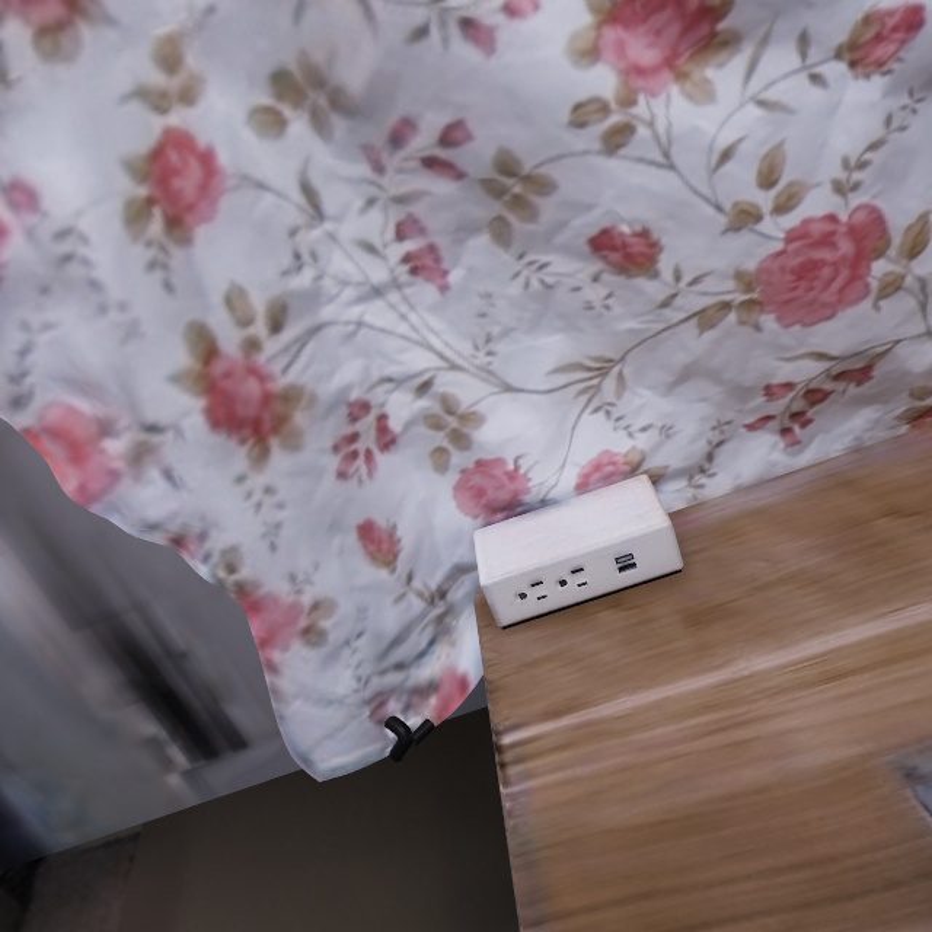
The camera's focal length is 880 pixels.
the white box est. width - 8.0 centimetres
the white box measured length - 14.0 centimetres
